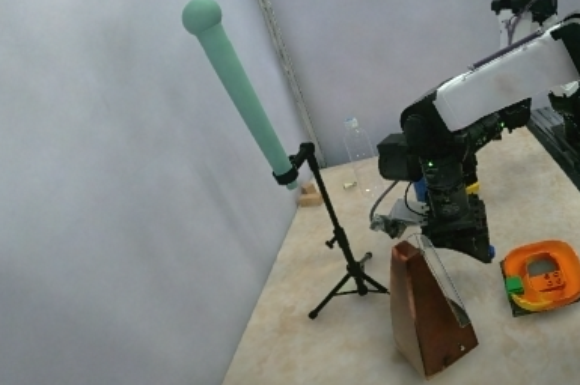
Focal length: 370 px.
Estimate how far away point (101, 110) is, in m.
0.444
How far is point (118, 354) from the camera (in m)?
0.372
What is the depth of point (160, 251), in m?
0.502
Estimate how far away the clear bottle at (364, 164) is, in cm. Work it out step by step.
True size ≈ 19.6 cm
Edges: (352, 126), (375, 197)
Size in pixels = sqrt((375 - 352)^2 + (197 - 126)^2) = 75 px
Depth = focal length * true size / size in pixels = 370 * 19.6 / 75 = 96.7 cm
